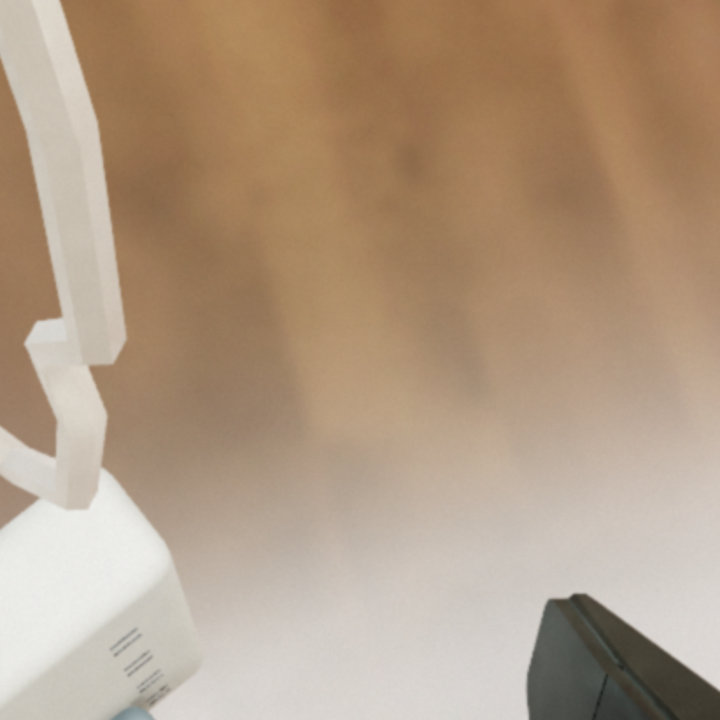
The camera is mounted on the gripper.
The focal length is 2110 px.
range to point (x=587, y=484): 781 mm
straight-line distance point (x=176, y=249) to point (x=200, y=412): 64 mm
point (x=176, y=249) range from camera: 789 mm
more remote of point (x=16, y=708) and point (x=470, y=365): Point (x=470, y=365)
